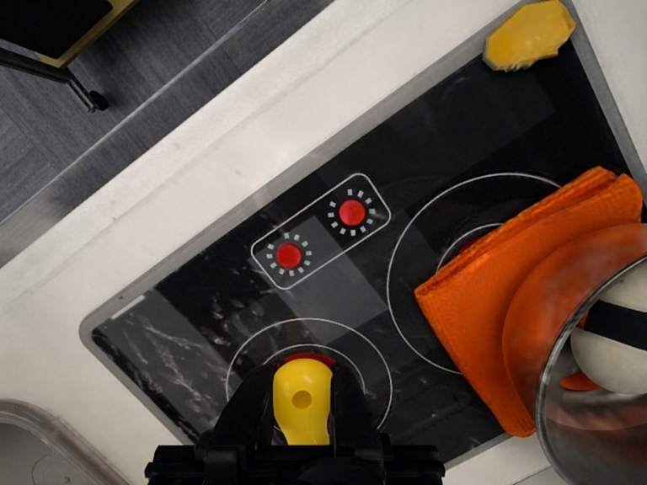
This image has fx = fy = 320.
nearer of the surface at [89, 353] and the surface at [483, 221]: the surface at [483, 221]
viewer distance to the surface at [417, 425]: 18.2 centimeters
the surface at [401, 156] camera depth: 14.6 centimeters
